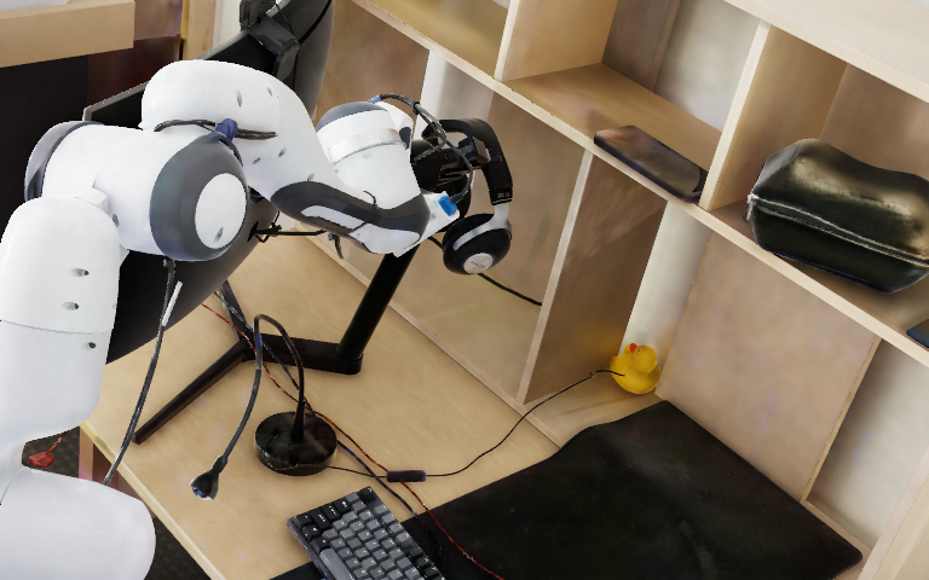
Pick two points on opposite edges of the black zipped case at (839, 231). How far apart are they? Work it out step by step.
True span ≈ 14.6 cm
Opposite edges: (825, 271), (864, 161)
Span in pixels = √((864 - 825)² + (271 - 161)²) = 117 px
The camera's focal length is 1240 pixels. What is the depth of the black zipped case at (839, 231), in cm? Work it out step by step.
Distance from the camera = focal length × true span / span in pixels = 1240 × 14.6 / 117 = 154.7 cm
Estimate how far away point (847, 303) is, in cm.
147.4
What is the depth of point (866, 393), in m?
1.818
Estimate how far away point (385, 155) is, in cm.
144.4
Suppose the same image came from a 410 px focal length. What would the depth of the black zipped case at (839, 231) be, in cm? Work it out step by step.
Distance from the camera = focal length × true span / span in pixels = 410 × 14.6 / 117 = 51.2 cm
